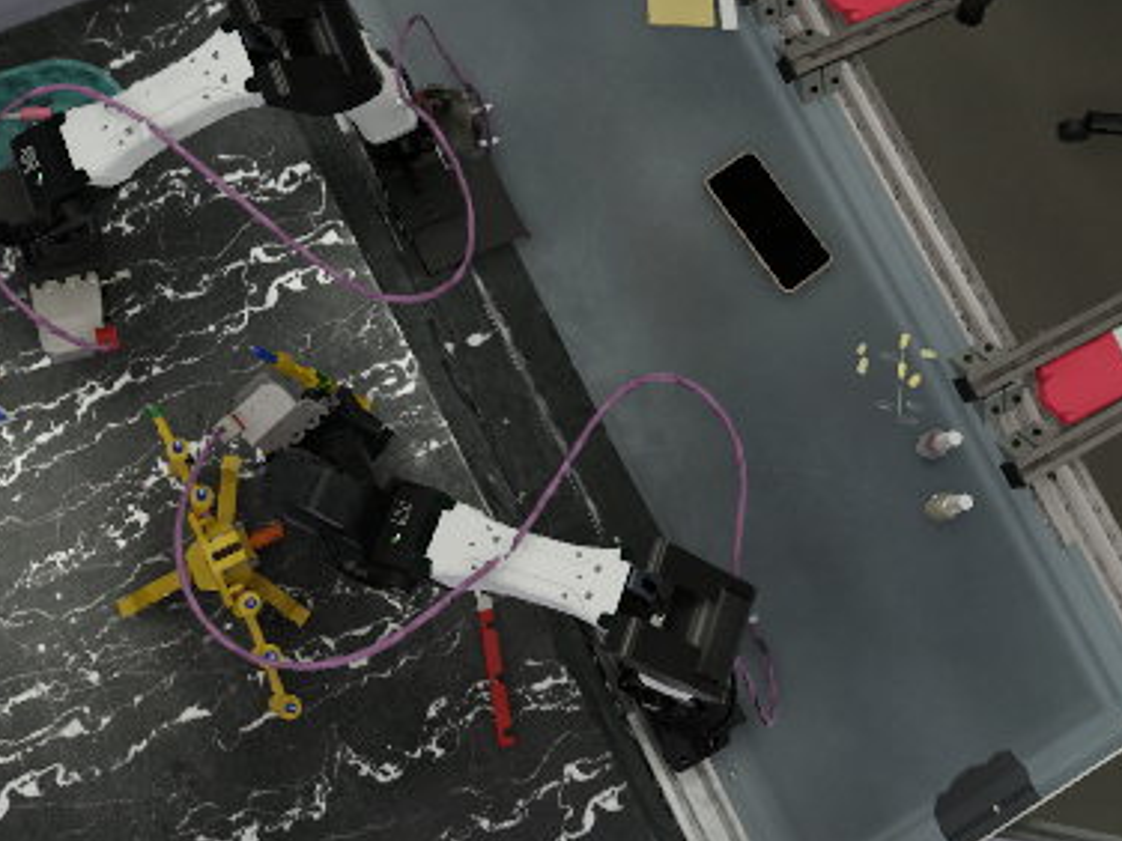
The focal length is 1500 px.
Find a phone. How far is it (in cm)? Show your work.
Location: (774, 231)
Edge pixels: (725, 165), (810, 280)
Span in the image = sqrt((810 - 725)^2 + (280 - 165)^2) = 143 px
Actual span: about 16.0 cm
Depth = focal length * actual span / span in the image = 1500 * 16.0 / 143 = 167.8 cm
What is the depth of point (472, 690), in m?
1.497
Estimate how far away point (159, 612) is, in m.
1.457
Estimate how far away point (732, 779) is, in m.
1.522
